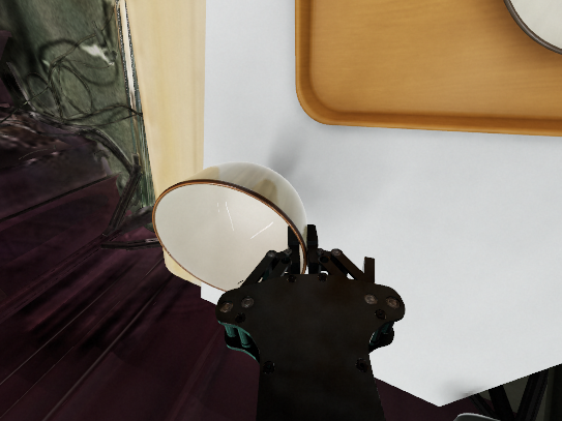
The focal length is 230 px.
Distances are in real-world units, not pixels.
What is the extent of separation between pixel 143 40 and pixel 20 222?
1304 mm

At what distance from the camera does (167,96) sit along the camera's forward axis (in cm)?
26.8

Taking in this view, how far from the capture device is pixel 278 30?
0.592 feet

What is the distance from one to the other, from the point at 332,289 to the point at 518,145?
18.7 centimetres

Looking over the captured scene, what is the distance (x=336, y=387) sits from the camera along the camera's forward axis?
0.083 meters

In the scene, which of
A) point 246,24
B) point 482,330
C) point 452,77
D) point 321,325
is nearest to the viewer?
point 321,325

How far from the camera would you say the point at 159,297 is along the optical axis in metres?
1.232

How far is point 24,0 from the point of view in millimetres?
972

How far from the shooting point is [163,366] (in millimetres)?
1068

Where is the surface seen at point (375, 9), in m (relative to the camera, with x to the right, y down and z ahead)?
(0.064, -0.136, 0.153)

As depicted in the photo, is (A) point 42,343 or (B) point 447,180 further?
(A) point 42,343

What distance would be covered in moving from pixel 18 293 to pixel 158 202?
1.258 m

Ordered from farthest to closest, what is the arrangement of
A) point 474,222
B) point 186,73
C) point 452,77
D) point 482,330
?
point 482,330 > point 186,73 > point 474,222 > point 452,77

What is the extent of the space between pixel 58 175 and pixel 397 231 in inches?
57.82

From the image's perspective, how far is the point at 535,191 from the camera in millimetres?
184

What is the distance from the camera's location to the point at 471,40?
14.6 cm

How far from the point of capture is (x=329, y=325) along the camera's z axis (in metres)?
0.102

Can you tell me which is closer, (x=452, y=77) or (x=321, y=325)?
(x=321, y=325)

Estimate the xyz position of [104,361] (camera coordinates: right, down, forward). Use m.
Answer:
(-0.737, 0.630, 0.994)

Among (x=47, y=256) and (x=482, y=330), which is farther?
(x=47, y=256)

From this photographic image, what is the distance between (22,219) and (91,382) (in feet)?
2.477

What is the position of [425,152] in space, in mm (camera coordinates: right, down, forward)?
(125, -50, 194)

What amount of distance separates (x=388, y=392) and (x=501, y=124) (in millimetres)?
1649
